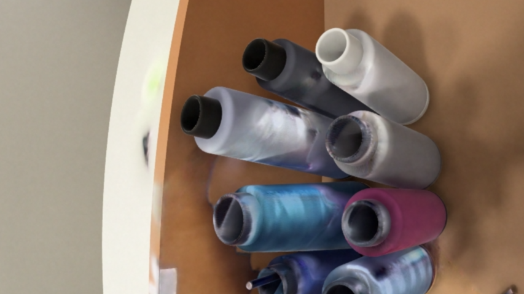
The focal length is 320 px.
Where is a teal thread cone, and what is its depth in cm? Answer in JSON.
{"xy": [250, 214], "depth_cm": 19.7}
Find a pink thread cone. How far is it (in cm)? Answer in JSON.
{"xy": [376, 220], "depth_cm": 21.8}
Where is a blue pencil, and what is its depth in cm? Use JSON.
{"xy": [278, 293], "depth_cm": 23.4}
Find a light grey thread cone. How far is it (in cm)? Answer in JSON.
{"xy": [373, 154], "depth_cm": 18.5}
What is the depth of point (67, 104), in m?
1.473
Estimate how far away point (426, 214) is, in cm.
20.6
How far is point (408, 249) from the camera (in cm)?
24.5
